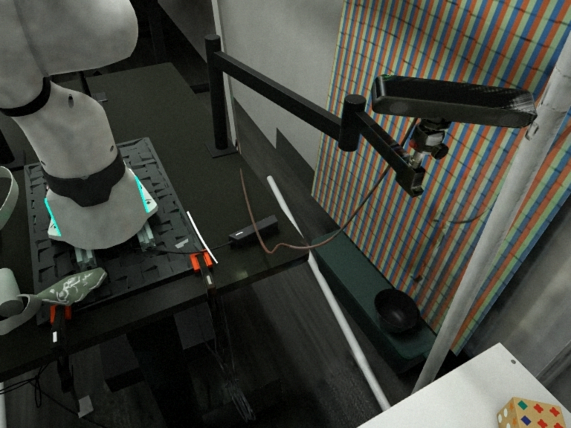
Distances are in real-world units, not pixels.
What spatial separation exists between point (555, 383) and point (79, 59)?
1516 millimetres

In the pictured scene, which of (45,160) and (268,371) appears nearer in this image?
(45,160)

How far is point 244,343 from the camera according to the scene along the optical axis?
1.545 meters

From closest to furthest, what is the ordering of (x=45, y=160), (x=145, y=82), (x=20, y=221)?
(x=45, y=160) → (x=20, y=221) → (x=145, y=82)

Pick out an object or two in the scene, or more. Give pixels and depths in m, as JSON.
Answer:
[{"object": "basin", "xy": [396, 315], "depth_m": 1.424}, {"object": "black hub", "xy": [244, 235], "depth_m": 0.738}]

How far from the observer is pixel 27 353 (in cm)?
59.1

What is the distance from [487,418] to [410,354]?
2.623 ft

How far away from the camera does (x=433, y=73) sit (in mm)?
1097

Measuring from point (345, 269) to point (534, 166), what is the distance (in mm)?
1082

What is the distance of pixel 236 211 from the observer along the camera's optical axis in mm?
825

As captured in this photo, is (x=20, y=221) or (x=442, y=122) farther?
(x=20, y=221)

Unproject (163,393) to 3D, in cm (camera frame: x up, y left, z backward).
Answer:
(-41.3, 28.2, -93.2)

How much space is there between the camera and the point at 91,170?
1.992ft

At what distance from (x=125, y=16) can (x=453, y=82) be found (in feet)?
1.325

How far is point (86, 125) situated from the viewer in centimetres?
56.9

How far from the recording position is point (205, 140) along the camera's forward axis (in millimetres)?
1017

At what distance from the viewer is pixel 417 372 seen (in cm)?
148.2

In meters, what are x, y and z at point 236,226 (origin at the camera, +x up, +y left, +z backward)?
(-0.024, 0.095, -0.794)
